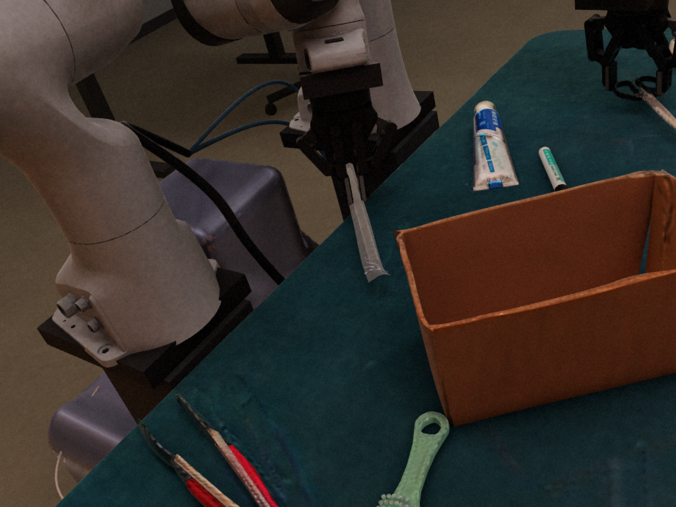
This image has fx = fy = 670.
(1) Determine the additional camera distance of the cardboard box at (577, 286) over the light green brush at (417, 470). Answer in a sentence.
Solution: The difference in camera distance, the cardboard box at (577, 286) minus the light green brush at (417, 470), is 0.124 meters.
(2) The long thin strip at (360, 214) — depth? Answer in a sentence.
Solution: The estimated depth of the long thin strip at (360, 214) from the camera is 0.826 meters.
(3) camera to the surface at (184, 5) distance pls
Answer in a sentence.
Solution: In camera coordinates, the surface at (184, 5) has a depth of 0.727 meters.
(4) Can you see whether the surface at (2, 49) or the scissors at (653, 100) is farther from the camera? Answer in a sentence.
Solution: Seen from the camera, of the surface at (2, 49) and the scissors at (653, 100) the further one is the scissors at (653, 100).
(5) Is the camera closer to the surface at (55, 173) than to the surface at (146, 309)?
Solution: Yes
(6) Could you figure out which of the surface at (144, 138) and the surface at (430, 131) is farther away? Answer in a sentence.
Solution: Checking the surface at (144, 138) against the surface at (430, 131), the farther from the camera turns out to be the surface at (430, 131).
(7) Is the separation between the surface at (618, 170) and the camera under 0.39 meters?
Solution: No
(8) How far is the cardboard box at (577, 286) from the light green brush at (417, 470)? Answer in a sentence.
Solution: Taking depth into account, the cardboard box at (577, 286) and the light green brush at (417, 470) are 0.258 meters apart.
